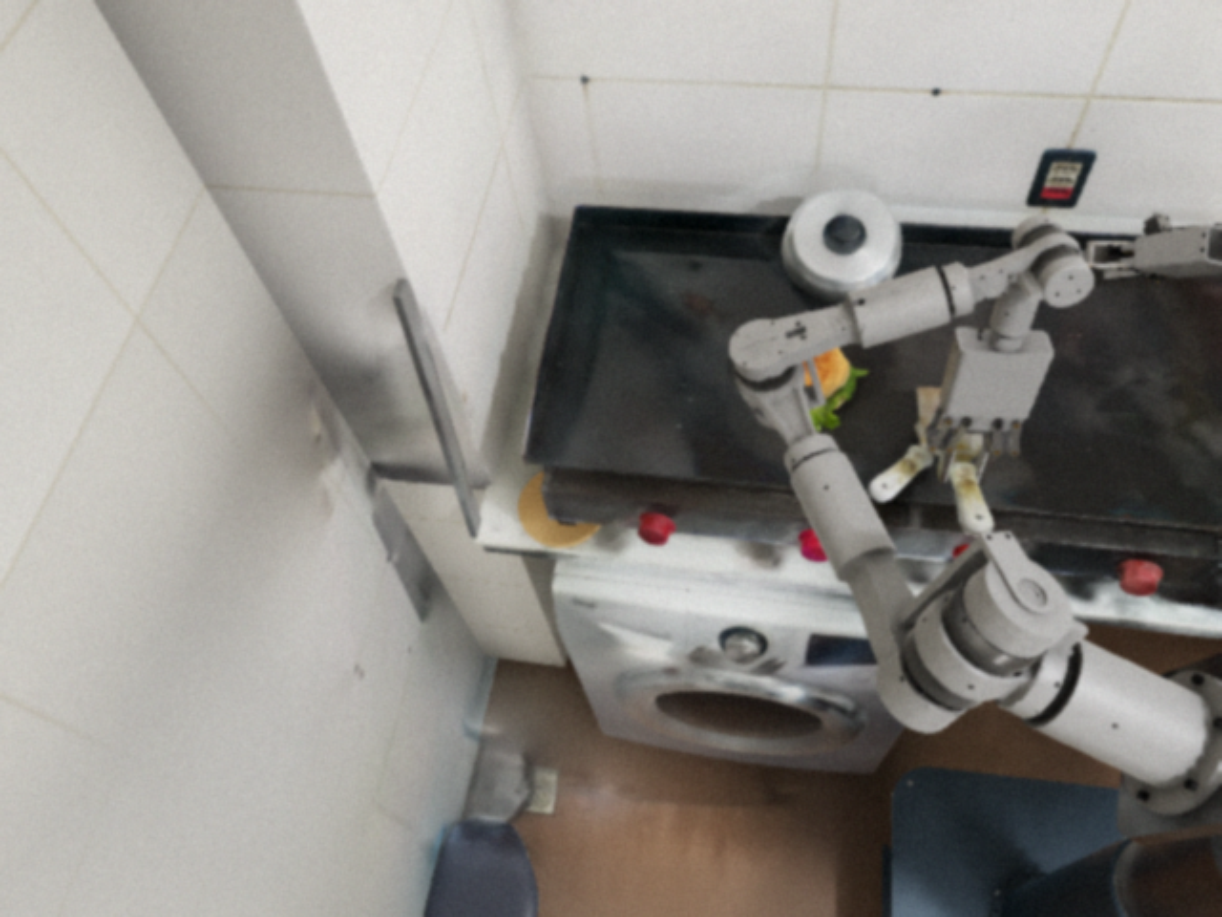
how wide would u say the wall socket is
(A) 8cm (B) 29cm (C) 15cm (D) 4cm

(A) 8cm

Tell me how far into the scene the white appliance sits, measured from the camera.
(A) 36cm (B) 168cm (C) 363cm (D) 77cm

(B) 168cm

